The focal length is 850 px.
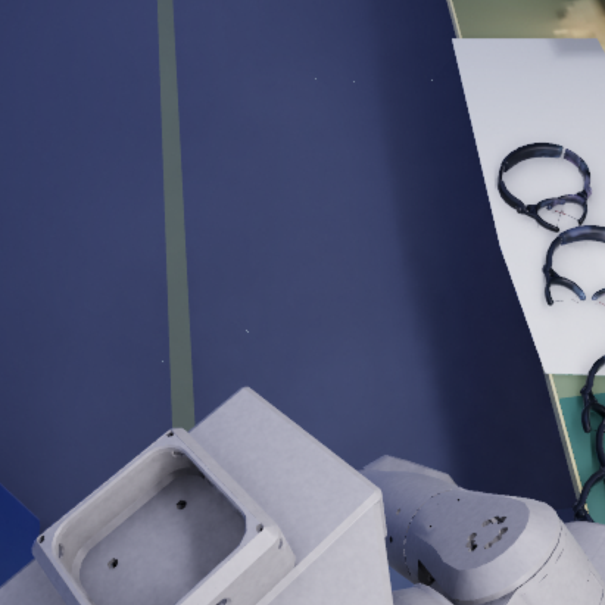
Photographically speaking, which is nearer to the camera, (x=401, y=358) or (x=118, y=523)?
(x=118, y=523)

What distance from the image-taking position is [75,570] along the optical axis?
0.605m

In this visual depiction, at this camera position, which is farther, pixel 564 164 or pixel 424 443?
pixel 424 443

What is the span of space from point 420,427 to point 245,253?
29.22 inches

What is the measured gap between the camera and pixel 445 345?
2212 mm

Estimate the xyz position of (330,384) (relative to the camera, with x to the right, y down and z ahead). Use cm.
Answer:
(7.3, 21.2, 218.9)

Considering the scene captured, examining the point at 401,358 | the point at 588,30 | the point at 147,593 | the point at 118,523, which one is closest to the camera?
the point at 147,593

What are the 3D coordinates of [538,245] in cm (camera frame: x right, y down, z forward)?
(40.2, -9.8, 142.8)

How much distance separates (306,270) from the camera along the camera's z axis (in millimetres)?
2405

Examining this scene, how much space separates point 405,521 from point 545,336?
0.555 metres

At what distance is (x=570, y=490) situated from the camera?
1951 mm

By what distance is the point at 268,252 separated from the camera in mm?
2457

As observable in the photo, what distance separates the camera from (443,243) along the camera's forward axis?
2.398m

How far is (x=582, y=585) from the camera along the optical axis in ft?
2.313

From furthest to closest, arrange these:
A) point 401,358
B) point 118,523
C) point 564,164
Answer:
1. point 401,358
2. point 564,164
3. point 118,523

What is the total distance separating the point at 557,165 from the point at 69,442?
1.384m

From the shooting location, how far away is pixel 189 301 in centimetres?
239.5

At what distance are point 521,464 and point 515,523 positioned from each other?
133.5cm

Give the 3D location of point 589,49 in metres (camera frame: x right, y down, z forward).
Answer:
(0.580, -0.512, 1.679)

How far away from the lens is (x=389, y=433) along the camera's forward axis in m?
2.092

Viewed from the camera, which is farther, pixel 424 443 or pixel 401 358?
pixel 401 358

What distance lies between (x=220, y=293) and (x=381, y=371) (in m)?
0.523

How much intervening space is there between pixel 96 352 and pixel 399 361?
81.9 centimetres
